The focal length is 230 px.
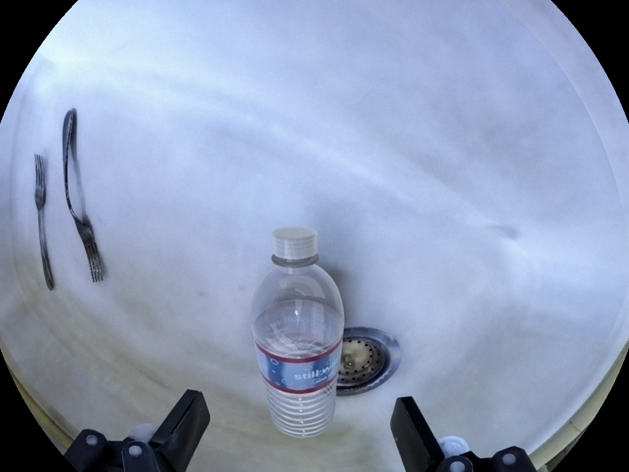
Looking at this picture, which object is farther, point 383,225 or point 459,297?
point 459,297

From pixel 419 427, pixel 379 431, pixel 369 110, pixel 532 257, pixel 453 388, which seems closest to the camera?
pixel 419 427

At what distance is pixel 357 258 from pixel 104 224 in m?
0.251

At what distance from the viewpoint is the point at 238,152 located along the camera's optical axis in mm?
154

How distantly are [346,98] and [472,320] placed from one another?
239 millimetres

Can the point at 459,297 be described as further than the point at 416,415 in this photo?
Yes

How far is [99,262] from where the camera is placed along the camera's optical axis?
0.173 meters

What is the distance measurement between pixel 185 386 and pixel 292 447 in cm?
17.9

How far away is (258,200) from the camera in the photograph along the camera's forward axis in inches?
6.51

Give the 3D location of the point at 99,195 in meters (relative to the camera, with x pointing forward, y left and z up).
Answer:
(0.158, 0.217, 0.041)

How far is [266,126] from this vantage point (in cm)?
13.8

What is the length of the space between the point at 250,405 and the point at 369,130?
1.054 feet

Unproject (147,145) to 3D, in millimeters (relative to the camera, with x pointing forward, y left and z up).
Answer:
(149, 142, 77)

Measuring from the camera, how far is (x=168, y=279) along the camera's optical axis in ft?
0.600

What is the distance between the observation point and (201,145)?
152 mm

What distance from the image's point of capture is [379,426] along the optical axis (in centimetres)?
23.4

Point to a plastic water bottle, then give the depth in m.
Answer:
[287, 319], 0.122 m

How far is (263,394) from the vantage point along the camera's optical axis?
0.227m
